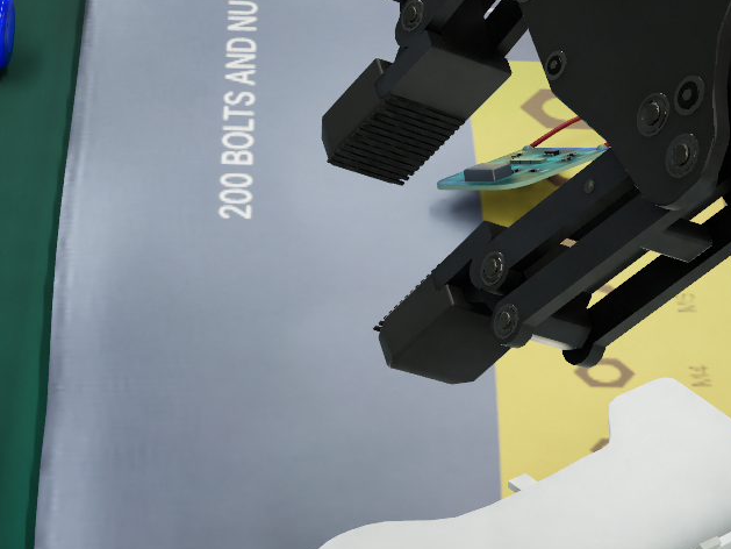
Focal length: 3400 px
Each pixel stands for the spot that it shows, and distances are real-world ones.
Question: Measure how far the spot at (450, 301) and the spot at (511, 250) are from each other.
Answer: ~1.5 cm

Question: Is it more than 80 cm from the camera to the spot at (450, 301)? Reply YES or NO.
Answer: NO

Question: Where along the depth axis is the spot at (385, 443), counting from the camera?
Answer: ~64.8 cm

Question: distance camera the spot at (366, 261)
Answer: ~70.7 cm

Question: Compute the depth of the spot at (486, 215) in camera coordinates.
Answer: ~72.5 cm

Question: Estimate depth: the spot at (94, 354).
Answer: ~67.1 cm

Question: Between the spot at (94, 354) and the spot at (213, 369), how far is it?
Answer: ~2.4 cm

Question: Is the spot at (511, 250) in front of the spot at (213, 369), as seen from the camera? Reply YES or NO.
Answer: YES

